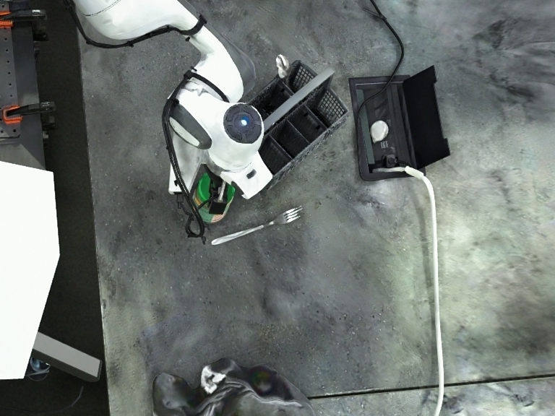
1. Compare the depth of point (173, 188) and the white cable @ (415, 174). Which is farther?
The white cable @ (415, 174)
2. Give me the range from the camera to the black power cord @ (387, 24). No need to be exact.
3.0 m
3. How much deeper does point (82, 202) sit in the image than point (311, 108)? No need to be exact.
0.9 m
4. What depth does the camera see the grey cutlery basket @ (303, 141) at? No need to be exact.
2.8 m
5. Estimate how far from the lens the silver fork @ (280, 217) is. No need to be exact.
2.8 m
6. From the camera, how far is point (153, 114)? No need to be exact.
2.8 m
